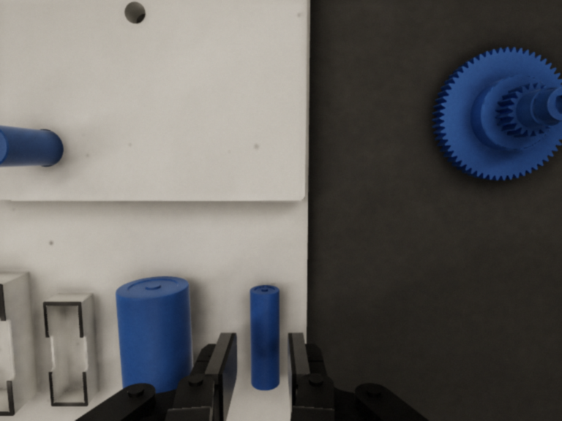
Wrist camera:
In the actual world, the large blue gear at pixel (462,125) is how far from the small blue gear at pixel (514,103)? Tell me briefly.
approx 2.5 cm
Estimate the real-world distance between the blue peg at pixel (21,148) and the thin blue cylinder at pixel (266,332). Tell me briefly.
About 13.1 cm apart.
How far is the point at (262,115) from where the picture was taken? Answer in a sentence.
Its depth is about 17.8 cm.
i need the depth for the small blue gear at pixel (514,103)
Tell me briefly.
Somewhere near 16.7 cm.
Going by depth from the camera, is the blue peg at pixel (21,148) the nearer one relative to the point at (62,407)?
Yes.
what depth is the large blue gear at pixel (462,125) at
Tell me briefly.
Around 18.9 cm.
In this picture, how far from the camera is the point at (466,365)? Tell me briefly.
Roughly 21.5 cm.
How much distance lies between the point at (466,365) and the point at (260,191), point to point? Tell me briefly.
approx 14.8 cm
